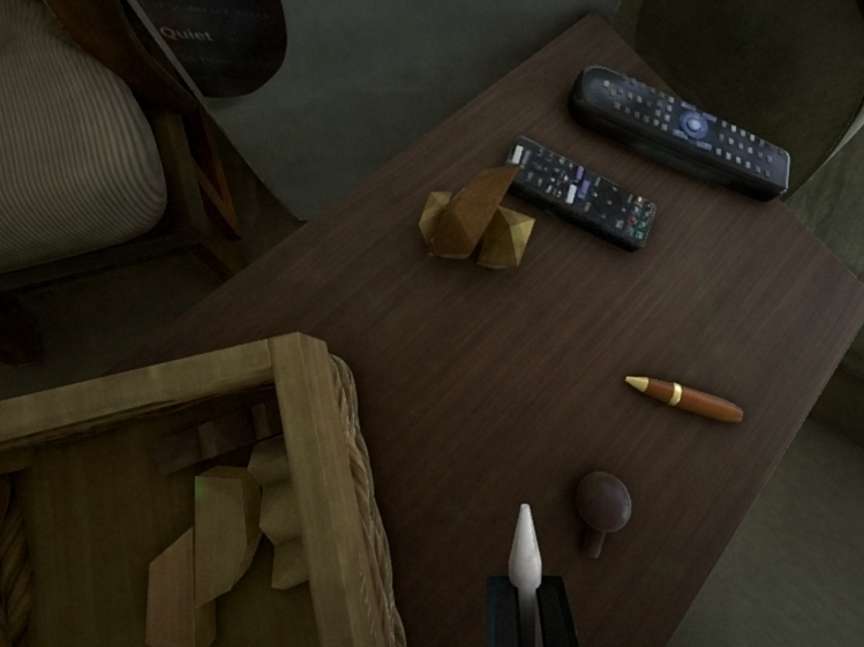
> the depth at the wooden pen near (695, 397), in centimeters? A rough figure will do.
Estimated at 29 cm.
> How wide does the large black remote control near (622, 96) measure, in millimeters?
The large black remote control near (622, 96): about 55 mm.
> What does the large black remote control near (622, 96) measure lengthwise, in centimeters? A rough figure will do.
That's around 21 cm.
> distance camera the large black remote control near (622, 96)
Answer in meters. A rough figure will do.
About 0.32 m from the camera.
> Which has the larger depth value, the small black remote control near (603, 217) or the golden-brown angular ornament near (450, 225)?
Looks like the small black remote control.
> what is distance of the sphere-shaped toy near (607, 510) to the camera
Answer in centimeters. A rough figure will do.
Estimated at 24 cm.
